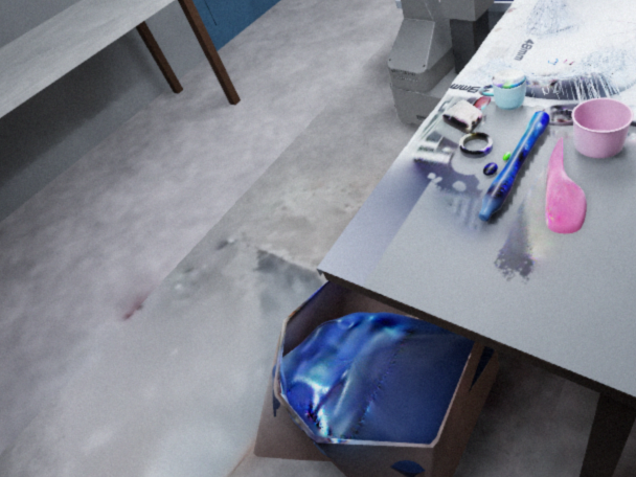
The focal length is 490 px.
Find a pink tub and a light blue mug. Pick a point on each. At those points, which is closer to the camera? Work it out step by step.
Pink tub: at (595, 116), depth ~ 101.3 cm
Light blue mug: at (503, 97), depth ~ 112.6 cm
Comparison: 101.3 < 112.6
Closer to the camera: pink tub
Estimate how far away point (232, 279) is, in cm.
198.2
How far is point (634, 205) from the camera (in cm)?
88.4
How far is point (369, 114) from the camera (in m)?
2.557
